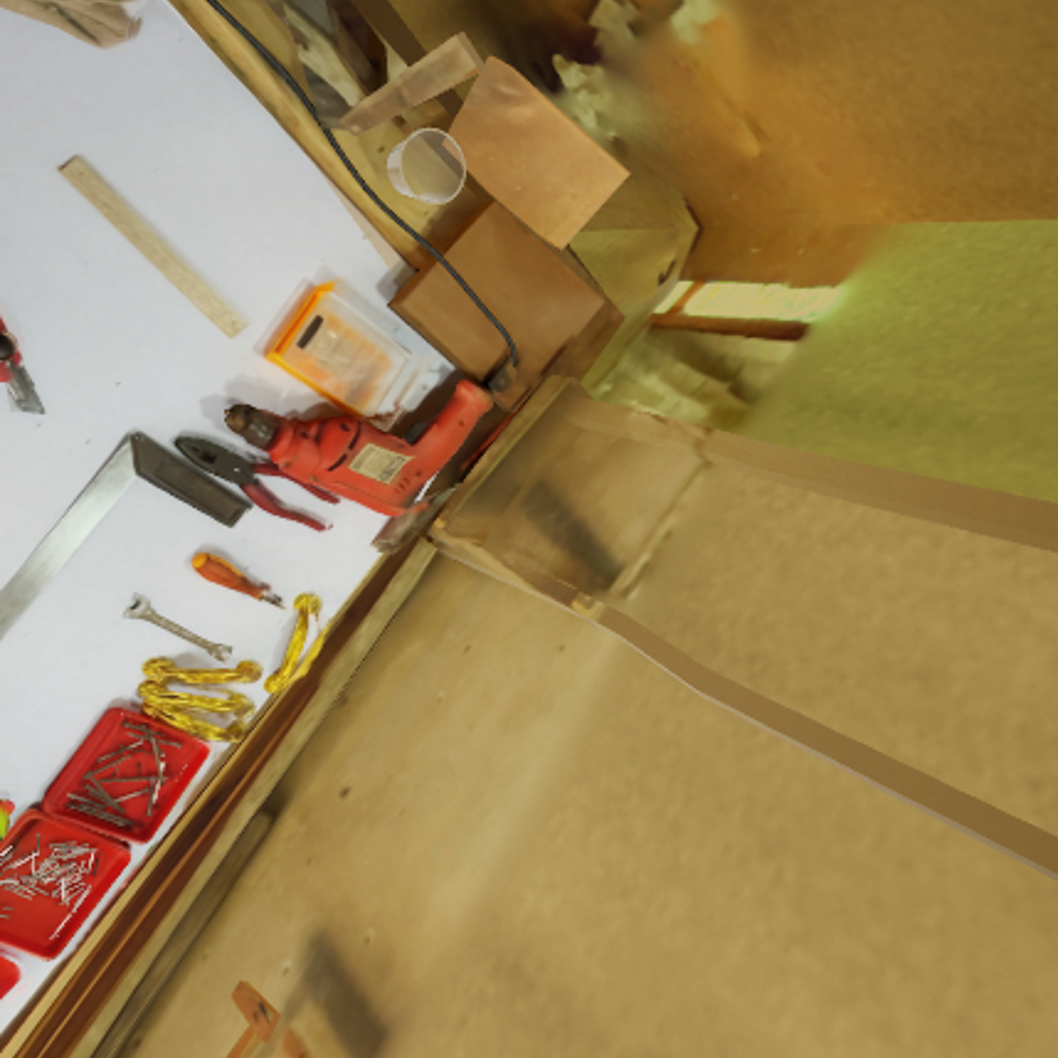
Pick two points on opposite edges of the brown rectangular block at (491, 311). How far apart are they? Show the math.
Real span ≈ 18.7 cm
Edges: (448, 360), (548, 249)
Span in the image = sqrt((548 - 448)^2 + (360 - 249)^2) = 149 px
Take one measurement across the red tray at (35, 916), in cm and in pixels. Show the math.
Real span ≈ 12.7 cm
Edges: (24, 951), (75, 826)
Span in the image = sqrt((75 - 24)^2 + (951 - 826)^2) = 135 px
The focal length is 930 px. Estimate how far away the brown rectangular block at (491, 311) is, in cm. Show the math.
Distance = focal length * real span / span in the image = 930 * 18.7 / 149 = 116.7 cm
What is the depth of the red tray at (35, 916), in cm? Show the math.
Distance = focal length * real span / span in the image = 930 * 12.7 / 135 = 87.5 cm
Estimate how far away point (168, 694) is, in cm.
94.0
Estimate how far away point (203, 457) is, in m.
0.938
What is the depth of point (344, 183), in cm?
98.0
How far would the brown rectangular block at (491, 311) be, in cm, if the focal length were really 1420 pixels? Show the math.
Distance = focal length * real span / span in the image = 1420 * 18.7 / 149 = 178.2 cm
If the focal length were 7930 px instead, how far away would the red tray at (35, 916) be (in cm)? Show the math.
Distance = focal length * real span / span in the image = 7930 * 12.7 / 135 = 746.0 cm
